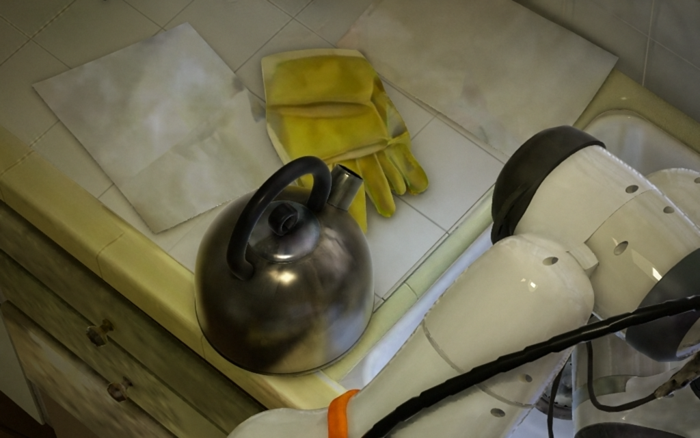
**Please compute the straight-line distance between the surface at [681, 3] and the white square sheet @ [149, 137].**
Approximately 0.61 meters

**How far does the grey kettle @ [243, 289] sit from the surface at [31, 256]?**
Approximately 0.43 meters

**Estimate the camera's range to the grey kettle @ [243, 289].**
Approximately 2.14 meters

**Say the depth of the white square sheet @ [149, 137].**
Approximately 2.38 meters

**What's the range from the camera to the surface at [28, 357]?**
Approximately 2.80 meters

